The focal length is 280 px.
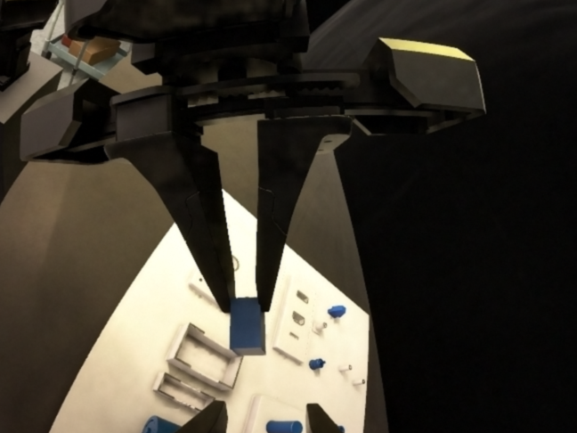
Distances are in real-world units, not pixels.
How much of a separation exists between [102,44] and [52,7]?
142.3 centimetres

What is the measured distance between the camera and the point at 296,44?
3.08 inches

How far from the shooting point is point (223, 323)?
0.927 ft

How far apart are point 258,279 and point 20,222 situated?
0.240 metres

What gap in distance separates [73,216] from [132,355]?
14.3 cm

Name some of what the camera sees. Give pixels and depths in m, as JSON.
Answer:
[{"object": "small blue cylinder", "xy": [279, 429], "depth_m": 0.219}, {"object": "blue rectangular block", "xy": [247, 329], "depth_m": 0.101}]

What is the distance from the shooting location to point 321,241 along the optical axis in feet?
1.729

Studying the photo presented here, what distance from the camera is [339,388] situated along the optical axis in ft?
1.152

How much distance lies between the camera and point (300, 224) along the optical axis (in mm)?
506

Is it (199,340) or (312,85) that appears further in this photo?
(199,340)

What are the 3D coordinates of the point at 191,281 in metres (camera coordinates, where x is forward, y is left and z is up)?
(0.273, 0.099, -0.066)

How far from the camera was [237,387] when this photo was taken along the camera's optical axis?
0.824ft

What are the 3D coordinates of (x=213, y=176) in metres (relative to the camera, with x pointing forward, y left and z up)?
(0.119, 0.033, 0.017)

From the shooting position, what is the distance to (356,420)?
13.31 inches

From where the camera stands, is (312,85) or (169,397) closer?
(312,85)

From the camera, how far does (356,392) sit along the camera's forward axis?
37.1 centimetres

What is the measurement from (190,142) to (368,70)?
0.074 metres

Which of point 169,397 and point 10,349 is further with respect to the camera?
point 169,397
